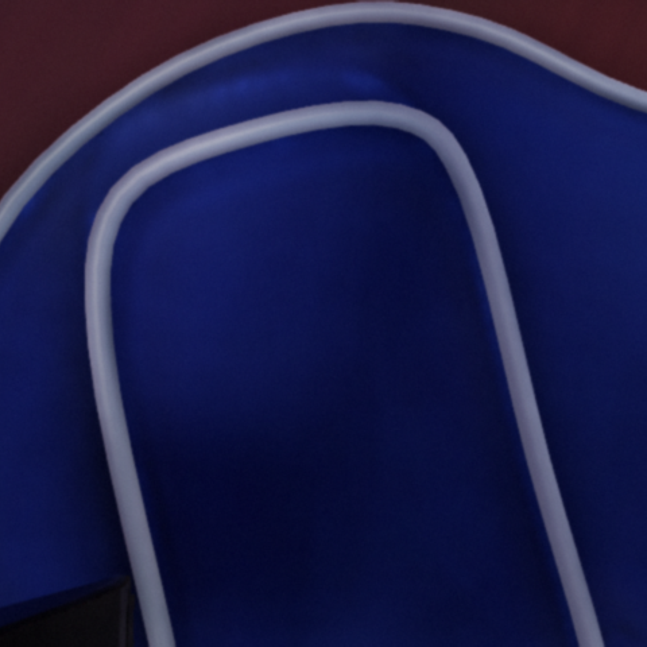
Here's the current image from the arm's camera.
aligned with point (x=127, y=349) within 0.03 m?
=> No
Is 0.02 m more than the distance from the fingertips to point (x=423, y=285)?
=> No
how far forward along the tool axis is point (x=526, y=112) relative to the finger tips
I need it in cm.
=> Approximately 2.8 cm
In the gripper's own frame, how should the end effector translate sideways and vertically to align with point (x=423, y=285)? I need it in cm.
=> Right 0.5 cm, then up 5.4 cm
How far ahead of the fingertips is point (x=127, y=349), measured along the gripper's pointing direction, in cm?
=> Approximately 0.6 cm
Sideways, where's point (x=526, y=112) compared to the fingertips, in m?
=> Right 0.033 m
